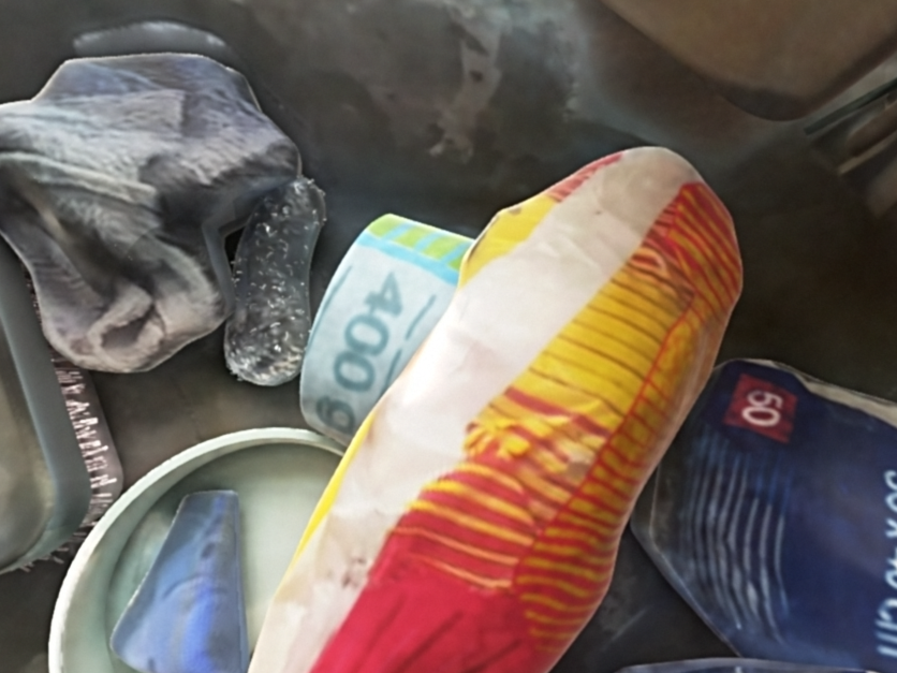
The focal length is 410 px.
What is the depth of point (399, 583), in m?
0.122
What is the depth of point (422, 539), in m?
0.120
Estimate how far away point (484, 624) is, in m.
0.125
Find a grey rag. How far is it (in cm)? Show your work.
Location: (113, 177)
Opposite edges: (27, 267), (257, 103)
Apparent size = sqrt((257 - 27)^2 + (267 - 103)^2) = 282 px
True size ≈ 12.5 cm
Distance = focal length * true size / apparent size = 410 * 12.5 / 282 = 18.2 cm
